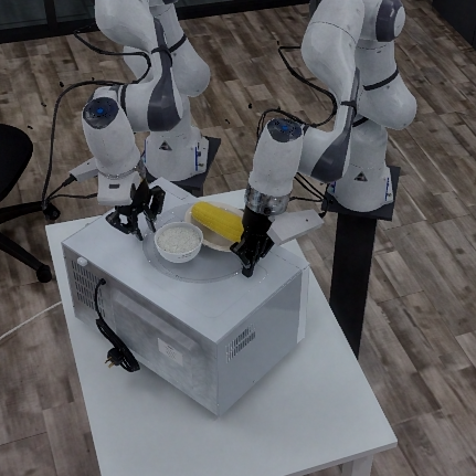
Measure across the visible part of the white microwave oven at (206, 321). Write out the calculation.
True span ≈ 52.4 cm
Endpoints: (69, 290), (298, 342)
Apparent span = √((298 - 69)² + (342 - 290)²) = 235 px
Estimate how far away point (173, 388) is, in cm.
196.3
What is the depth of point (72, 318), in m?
2.081
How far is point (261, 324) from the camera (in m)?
1.855
